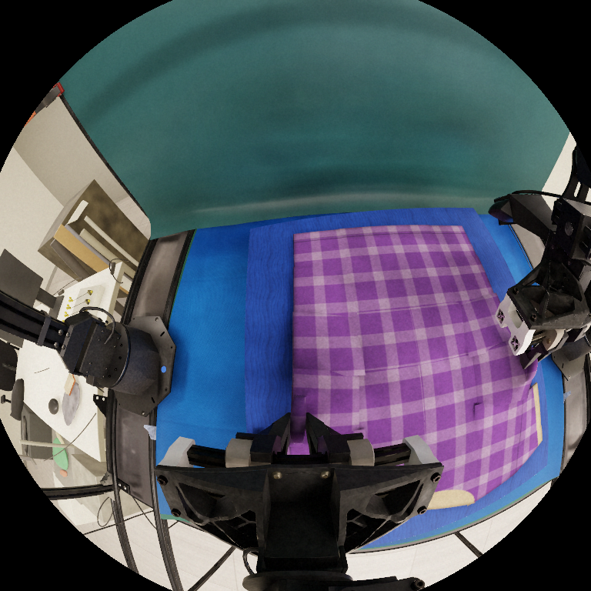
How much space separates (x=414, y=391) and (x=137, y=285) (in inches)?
24.91

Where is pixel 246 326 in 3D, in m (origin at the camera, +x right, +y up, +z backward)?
(-0.064, -0.041, -0.280)

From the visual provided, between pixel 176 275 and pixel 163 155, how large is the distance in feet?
0.92

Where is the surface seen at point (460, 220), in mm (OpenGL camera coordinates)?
(294, 134, -300)

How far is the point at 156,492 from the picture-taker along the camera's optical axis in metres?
0.24

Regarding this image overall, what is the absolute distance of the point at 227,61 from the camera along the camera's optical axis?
0.20 meters

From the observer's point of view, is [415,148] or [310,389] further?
[415,148]

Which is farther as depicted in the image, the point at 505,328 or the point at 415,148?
the point at 415,148

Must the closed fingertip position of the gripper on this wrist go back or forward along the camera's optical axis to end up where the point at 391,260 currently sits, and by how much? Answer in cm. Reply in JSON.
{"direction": "forward", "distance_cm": 10.5}

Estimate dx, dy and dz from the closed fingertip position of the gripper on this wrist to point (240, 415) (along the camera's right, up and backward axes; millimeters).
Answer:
(-93, -83, -139)

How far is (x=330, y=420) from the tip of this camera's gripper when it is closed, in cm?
3.9

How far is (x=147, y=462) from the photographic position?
286 mm

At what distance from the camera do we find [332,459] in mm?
90

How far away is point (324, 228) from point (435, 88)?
14.15 inches

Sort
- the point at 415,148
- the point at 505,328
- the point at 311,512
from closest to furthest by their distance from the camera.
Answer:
the point at 311,512 → the point at 505,328 → the point at 415,148

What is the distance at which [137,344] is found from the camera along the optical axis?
30.4 cm

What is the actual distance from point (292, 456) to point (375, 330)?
179 millimetres

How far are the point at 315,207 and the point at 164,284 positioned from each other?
406mm

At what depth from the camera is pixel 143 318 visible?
15.50 inches

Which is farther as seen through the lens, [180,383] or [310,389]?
[180,383]

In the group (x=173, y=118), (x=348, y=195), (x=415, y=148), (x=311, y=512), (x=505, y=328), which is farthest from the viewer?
(x=348, y=195)

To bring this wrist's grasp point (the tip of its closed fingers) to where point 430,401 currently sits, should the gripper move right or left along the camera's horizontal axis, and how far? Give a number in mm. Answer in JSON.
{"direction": "right", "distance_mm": 149}

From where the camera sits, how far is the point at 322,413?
0.19 m

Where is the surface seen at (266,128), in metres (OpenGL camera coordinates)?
(-0.054, 0.315, -0.330)

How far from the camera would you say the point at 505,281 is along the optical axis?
0.778 ft

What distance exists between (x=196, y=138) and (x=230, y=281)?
0.31 m

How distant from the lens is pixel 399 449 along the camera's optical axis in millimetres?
97
